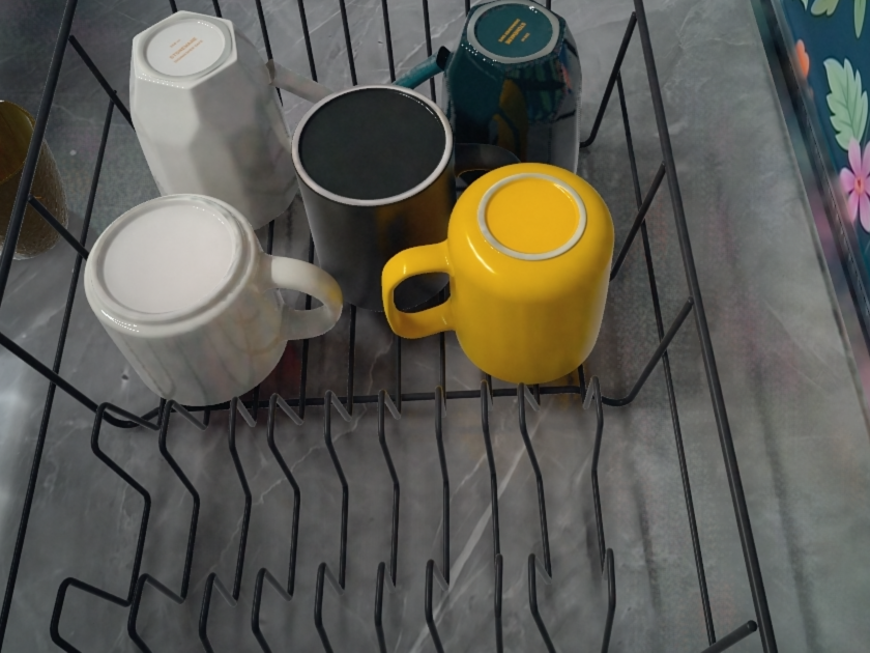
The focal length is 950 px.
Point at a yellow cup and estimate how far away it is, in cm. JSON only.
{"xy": [529, 224], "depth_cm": 45.0}
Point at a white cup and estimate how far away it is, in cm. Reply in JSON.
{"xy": [182, 324], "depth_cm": 44.2}
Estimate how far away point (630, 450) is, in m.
0.522
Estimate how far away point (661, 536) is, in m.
0.496
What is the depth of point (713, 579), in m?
0.484
